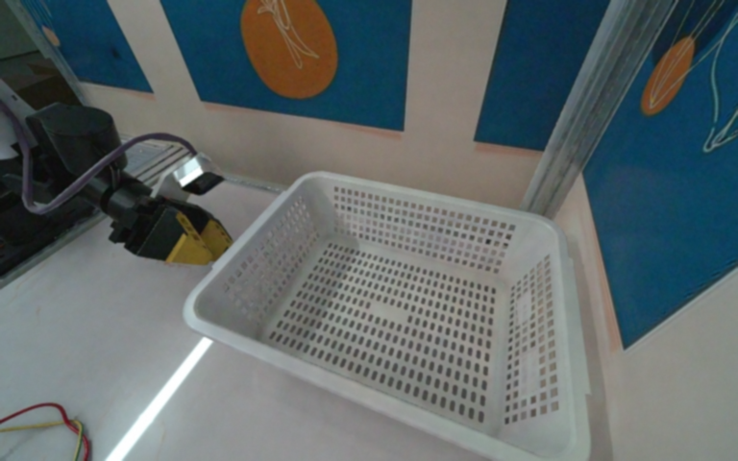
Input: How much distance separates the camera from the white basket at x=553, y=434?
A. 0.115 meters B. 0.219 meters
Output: B
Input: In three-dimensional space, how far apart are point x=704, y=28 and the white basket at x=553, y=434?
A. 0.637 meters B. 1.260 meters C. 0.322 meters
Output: C
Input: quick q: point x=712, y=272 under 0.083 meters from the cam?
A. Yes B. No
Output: B
